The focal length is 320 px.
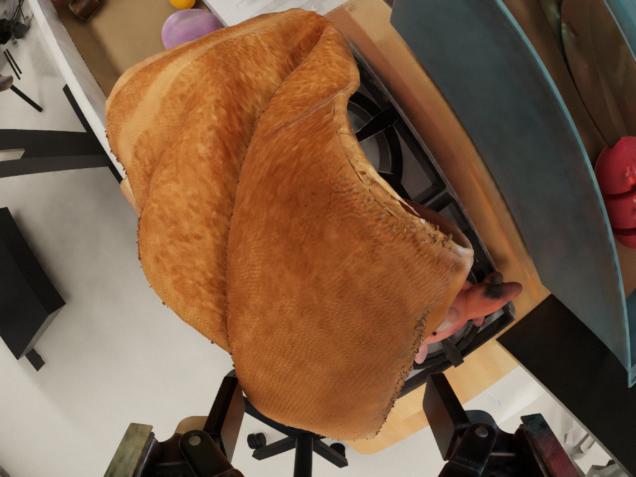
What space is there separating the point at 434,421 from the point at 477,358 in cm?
21.0

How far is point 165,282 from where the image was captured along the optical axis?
0.124 m

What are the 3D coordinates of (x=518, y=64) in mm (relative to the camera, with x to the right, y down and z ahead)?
(75, -65, 93)

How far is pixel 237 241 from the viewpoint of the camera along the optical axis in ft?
0.369

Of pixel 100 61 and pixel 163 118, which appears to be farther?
pixel 100 61

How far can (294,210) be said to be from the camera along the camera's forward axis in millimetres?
86

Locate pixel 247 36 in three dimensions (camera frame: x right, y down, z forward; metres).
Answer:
(-0.034, -0.097, 0.133)

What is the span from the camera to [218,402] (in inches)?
4.47

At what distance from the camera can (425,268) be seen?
0.244 feet

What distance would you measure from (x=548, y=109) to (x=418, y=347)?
101 millimetres

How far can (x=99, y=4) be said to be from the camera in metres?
0.274

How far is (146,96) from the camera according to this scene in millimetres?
128

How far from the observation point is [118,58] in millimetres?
299

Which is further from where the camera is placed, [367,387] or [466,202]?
[466,202]

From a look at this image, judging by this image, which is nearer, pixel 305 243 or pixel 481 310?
pixel 305 243

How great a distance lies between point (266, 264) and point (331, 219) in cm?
3.0

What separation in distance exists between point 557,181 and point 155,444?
194mm
